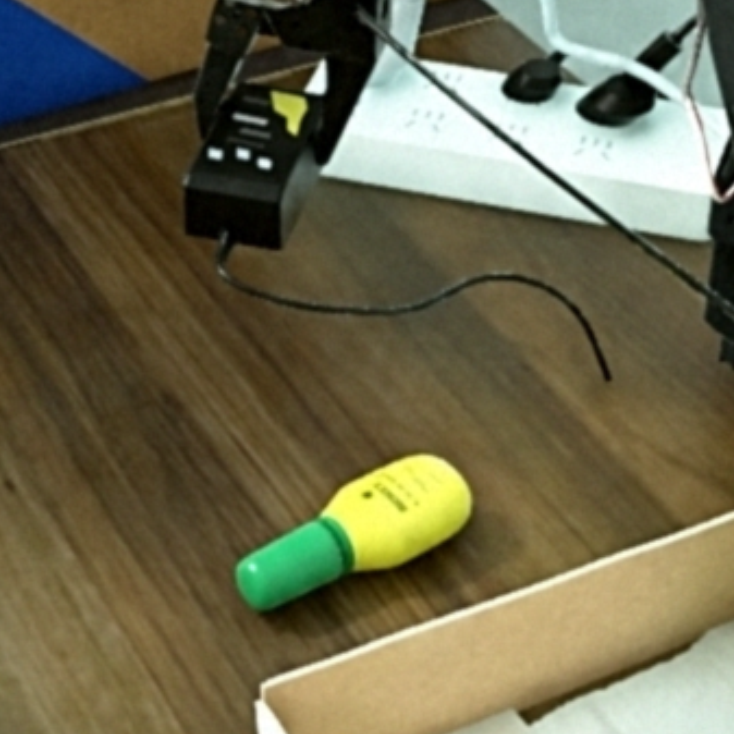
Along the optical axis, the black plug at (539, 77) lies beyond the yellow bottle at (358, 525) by 22.4 cm.
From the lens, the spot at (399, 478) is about 88.4 cm away.
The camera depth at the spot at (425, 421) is 95.1 cm.
